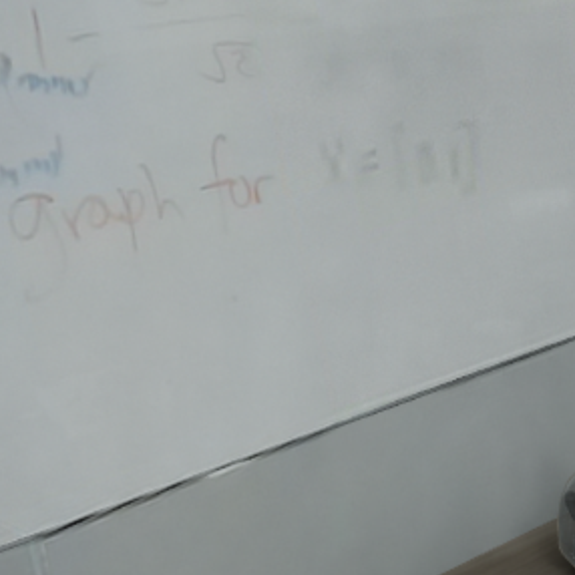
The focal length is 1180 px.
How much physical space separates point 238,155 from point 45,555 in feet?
1.205

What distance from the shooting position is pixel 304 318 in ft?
3.508

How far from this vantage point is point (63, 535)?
946 mm

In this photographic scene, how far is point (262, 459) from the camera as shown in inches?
41.77

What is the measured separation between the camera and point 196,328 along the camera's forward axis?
99.9cm

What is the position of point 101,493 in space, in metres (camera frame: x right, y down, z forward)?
(-0.153, 0.170, 0.962)

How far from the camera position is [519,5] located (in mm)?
1183

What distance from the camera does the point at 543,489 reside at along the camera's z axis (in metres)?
1.306

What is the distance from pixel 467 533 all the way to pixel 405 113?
1.464 feet

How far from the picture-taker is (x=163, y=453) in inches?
39.15

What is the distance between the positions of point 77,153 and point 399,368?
15.74 inches

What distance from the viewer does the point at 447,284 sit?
1.173m

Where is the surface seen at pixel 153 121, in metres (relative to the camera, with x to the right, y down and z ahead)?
(-0.106, -0.131, 0.952)

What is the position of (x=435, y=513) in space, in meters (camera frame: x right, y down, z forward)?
(0.152, 0.232, 1.207)

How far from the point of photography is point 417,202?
1.134 metres
